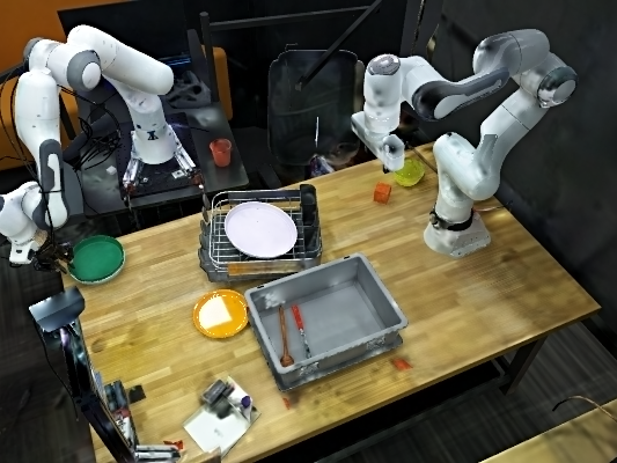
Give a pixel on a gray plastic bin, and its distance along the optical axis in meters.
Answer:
(336, 323), 1.703 meters

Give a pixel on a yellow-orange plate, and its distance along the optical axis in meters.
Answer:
[222, 320], 1.707 meters

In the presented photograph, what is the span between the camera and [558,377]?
93.83 inches

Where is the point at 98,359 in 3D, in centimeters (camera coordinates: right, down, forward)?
(-61.3, 37.5, 161.6)

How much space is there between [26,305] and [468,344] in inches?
80.31

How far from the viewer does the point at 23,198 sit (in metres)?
1.545

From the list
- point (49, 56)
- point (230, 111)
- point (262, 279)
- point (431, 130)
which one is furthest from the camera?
point (230, 111)

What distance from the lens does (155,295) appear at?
177.0cm

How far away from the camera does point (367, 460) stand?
2142 mm

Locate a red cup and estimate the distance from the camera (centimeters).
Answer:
[219, 151], 212.8 centimeters

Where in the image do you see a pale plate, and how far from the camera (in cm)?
[270, 237], 184.1 cm

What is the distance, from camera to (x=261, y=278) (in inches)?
70.26

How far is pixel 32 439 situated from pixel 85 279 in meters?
0.870

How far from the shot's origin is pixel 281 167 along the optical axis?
3273mm

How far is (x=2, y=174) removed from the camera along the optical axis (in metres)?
3.220

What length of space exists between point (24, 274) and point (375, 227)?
71.62 inches

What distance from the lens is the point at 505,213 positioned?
202.6 cm

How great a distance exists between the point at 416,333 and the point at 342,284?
27.7 cm

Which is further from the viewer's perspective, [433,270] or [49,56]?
[433,270]

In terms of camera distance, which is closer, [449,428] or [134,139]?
[134,139]

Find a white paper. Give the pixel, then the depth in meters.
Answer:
(206, 423), 1.487 meters

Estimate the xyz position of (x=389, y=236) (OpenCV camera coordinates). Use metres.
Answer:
(0.281, 0.018, 1.947)

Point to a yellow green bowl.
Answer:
(412, 164)
